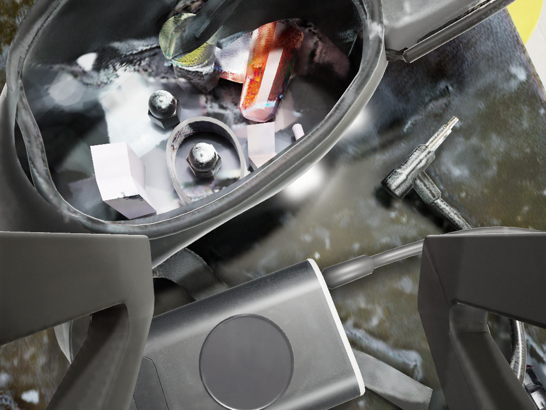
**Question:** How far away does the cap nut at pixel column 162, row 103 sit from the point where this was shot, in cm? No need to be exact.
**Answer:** Depth: 28cm.

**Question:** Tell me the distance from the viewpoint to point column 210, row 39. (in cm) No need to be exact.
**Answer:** I'd say 26cm.

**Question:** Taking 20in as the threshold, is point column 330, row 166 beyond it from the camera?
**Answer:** no

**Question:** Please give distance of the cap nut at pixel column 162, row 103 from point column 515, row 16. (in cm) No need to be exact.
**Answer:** Approximately 62cm.

